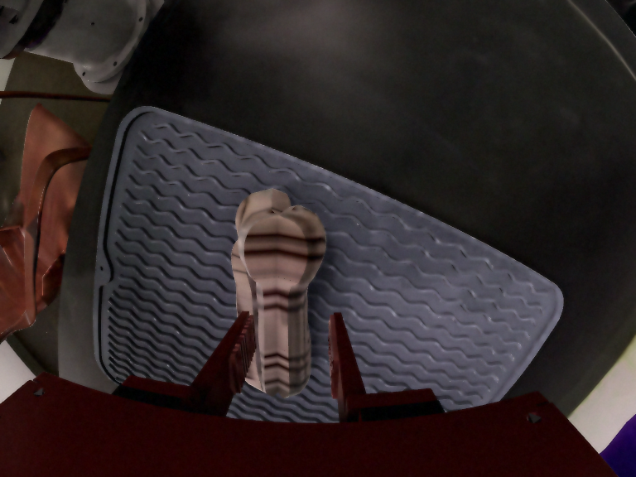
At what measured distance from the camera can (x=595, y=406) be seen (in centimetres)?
19.9

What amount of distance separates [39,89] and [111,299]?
71.92 inches

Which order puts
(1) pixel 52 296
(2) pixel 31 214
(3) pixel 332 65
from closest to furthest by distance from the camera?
1. (3) pixel 332 65
2. (2) pixel 31 214
3. (1) pixel 52 296

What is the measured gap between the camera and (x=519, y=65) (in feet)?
0.511

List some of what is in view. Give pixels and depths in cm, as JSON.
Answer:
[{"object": "plaid cloth", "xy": [267, 252], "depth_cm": 16.3}]

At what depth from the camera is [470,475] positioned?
0.137 ft

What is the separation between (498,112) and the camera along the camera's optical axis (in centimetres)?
16.8

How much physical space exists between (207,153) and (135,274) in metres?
0.125

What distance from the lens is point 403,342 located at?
21.4 cm

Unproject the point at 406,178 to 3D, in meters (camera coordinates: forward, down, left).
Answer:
(0.186, -0.039, -0.058)

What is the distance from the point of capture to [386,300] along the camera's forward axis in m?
0.207

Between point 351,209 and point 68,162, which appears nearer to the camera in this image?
point 351,209

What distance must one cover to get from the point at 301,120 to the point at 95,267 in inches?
8.97

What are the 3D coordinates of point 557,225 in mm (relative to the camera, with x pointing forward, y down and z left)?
(181, -10, -188)

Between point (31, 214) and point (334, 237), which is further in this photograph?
point (31, 214)

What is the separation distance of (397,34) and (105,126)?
24.0 cm

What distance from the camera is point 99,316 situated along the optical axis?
0.241m

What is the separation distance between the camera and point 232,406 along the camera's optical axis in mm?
244
